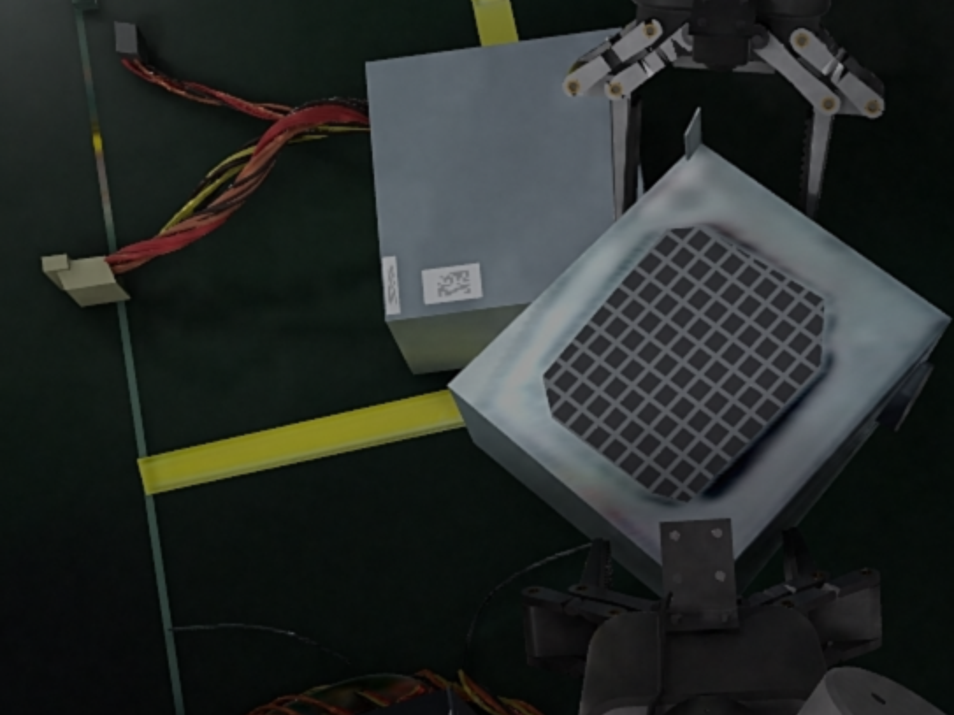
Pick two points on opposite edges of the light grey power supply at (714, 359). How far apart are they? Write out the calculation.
True size ≈ 17.3 cm
Edge pixels: (569, 521), (829, 233)
Size in pixels = √((829 − 569)² + (521 − 233)²) = 388 px
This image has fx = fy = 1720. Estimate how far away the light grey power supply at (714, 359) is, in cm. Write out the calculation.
Distance from the camera = focal length × true size ÷ size in pixels = 1720 × 17.3 ÷ 388 = 76.7 cm
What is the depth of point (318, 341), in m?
0.978
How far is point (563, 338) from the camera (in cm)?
75.9
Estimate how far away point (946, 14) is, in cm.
100.8
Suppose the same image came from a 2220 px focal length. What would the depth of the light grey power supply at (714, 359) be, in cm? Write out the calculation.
Distance from the camera = focal length × true size ÷ size in pixels = 2220 × 17.3 ÷ 388 = 99.0 cm
